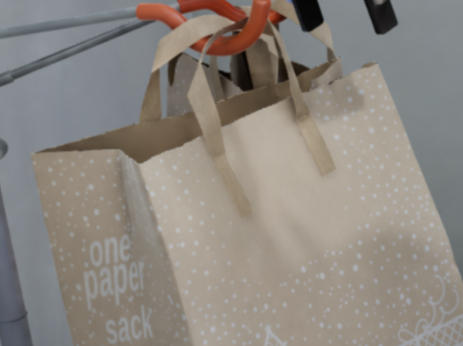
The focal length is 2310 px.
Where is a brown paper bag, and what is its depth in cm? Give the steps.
Position in the image: (163, 284)
Edge pixels: (59, 285), (431, 197)
Apparent span = √((431 - 59)² + (285 - 197)²) = 382 px
Real span ≈ 32.4 cm
Depth = focal length × real span / apparent span = 2310 × 32.4 / 382 = 195.9 cm
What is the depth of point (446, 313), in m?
1.959
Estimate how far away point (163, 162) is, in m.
1.782
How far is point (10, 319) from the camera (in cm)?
209.3
